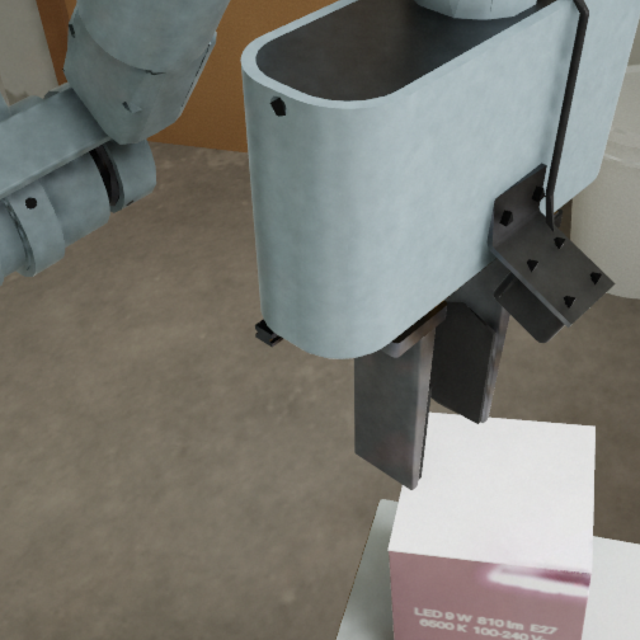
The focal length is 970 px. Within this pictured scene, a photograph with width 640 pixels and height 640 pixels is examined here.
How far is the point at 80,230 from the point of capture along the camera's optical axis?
0.461m

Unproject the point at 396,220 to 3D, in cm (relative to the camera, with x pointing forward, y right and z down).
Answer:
(25.5, 2.0, -2.6)

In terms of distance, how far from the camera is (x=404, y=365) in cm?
33.4

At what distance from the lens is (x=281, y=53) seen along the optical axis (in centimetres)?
24.7

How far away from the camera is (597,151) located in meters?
0.342

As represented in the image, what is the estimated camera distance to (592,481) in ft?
1.400

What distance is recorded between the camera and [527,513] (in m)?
0.416

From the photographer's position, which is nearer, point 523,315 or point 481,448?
point 523,315

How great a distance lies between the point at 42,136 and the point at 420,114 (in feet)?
0.771

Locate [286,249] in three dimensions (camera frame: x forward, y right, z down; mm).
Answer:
(263, -9, -19)

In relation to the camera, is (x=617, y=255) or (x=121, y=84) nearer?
(x=121, y=84)

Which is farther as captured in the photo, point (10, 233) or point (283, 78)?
point (10, 233)

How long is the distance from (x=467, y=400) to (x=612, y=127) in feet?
4.702

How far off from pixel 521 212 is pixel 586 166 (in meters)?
0.049

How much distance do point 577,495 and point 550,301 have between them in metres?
0.155

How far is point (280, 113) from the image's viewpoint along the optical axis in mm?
236

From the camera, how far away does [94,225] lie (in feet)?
1.535

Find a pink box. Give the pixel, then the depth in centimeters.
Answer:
(518, 621), 41.8 centimeters
